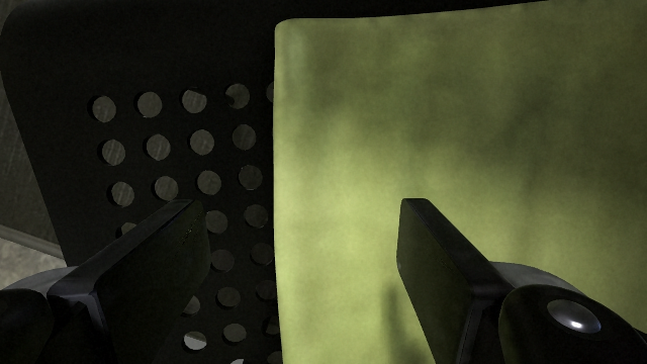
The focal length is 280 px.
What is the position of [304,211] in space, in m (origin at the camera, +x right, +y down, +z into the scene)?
(-0.009, 0.015, 0.137)

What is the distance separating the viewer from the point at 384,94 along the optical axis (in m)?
0.132

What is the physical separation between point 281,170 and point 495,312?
10.9cm

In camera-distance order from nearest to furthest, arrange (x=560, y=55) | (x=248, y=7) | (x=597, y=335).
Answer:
(x=597, y=335), (x=560, y=55), (x=248, y=7)

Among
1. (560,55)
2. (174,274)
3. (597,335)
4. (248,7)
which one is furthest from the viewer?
(248,7)

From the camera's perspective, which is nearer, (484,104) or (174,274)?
(174,274)

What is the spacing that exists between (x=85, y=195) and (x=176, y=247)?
0.121 metres

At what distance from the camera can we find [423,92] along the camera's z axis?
0.441 feet

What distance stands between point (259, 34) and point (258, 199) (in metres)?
0.089

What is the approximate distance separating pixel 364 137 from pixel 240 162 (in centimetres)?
6.8

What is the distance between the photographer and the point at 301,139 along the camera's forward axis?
0.134m

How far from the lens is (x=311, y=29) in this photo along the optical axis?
0.129 m

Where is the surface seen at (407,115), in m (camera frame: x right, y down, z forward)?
(0.041, -0.032, 0.135)

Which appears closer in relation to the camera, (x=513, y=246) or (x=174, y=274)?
(x=174, y=274)

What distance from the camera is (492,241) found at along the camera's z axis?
140 mm

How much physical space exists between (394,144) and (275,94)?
2.45 inches

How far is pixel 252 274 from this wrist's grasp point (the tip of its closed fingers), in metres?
0.092

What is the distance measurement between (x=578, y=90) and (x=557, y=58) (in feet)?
0.060

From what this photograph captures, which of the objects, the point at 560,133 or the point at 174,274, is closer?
the point at 174,274

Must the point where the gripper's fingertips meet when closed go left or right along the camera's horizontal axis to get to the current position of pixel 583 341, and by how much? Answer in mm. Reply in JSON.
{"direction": "right", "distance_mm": 32}

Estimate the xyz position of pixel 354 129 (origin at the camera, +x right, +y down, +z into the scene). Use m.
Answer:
(0.015, -0.025, 0.134)

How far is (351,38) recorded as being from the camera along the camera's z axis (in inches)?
5.11

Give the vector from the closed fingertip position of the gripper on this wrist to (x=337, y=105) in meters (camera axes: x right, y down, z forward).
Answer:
(0.013, -0.049, 0.052)

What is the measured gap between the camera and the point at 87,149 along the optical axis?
14.1 centimetres

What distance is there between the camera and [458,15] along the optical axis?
0.428 ft

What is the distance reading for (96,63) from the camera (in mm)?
138

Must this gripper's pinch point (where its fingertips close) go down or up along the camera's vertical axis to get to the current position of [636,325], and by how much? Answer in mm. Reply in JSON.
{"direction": "down", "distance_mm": 61}
